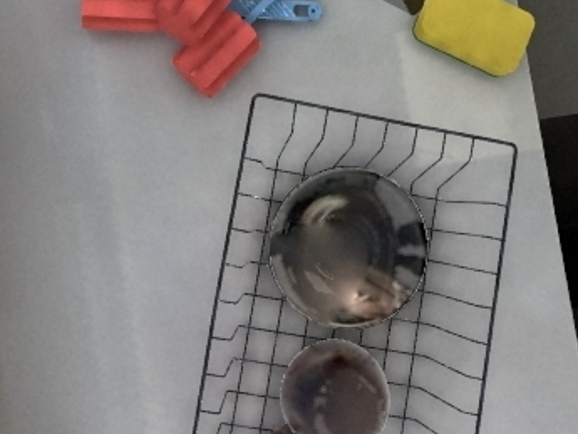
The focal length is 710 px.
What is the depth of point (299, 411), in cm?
63.8
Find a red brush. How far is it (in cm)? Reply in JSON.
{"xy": [193, 17], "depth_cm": 64.1}
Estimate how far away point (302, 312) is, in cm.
67.7
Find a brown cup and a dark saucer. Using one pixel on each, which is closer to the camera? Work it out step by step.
Brown cup: at (342, 418), depth ≈ 62.3 cm
Dark saucer: at (337, 218), depth ≈ 70.3 cm
Depths: 62.3 < 70.3
Answer: brown cup
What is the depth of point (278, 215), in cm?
68.1
